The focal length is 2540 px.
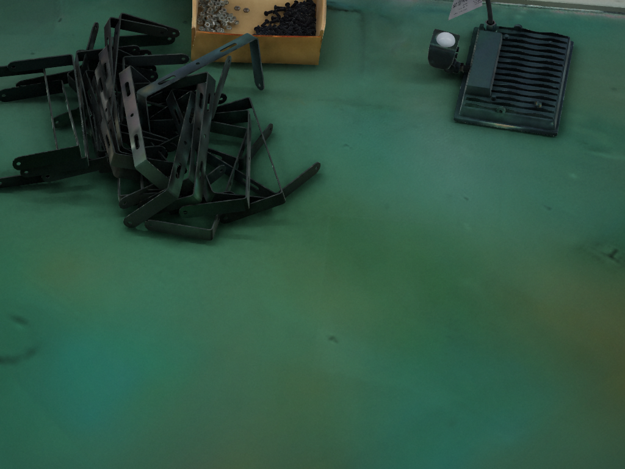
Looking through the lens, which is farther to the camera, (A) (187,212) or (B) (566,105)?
(B) (566,105)

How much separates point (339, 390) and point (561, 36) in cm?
66.0

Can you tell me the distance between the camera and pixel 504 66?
3.155 metres

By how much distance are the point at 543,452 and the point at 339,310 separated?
0.299 m

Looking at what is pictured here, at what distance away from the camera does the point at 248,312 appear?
285.8 centimetres

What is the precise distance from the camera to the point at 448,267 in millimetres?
2921

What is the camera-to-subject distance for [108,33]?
3.080m

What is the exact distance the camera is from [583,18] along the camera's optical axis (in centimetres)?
326.1

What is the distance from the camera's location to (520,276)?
2.915 metres

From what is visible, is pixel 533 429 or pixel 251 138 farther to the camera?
pixel 251 138

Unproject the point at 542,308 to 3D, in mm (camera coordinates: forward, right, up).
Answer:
(2880, 261, -83)

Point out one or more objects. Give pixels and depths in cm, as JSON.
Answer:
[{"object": "dark grey bracket", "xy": [140, 153], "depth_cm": 294.2}, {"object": "black ribbed panel", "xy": [513, 91], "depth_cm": 312.2}]

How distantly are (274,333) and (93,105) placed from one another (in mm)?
402

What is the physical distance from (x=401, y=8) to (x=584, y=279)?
1.719 ft

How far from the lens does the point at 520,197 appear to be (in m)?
3.012

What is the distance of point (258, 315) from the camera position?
2.855 meters

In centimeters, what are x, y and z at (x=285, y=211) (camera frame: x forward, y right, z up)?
(297.9, -3.1, 2.7)

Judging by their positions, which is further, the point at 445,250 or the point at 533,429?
the point at 445,250
